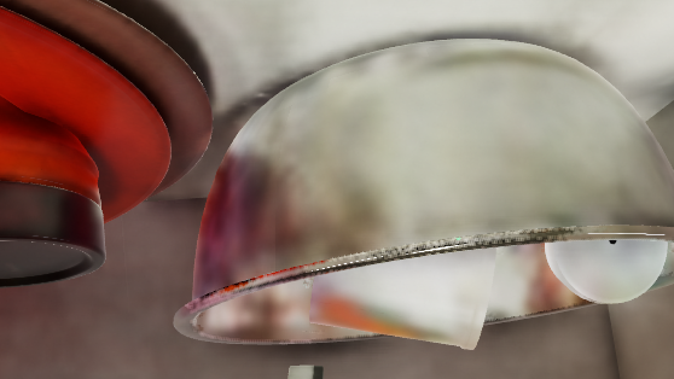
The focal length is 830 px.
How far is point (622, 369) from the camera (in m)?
0.39
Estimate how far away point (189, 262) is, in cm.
38.0
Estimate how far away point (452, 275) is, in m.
0.23
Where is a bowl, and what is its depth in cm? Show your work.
Pixel: (296, 203)
Edge pixels: (202, 215), (666, 156)
Size in the image = √((666 - 202)² + (215 - 156)²) = 468 px
Physical size ≈ 13.8 cm
Depth = focal length · physical size / size in the image = 830 · 13.8 / 468 = 24.5 cm
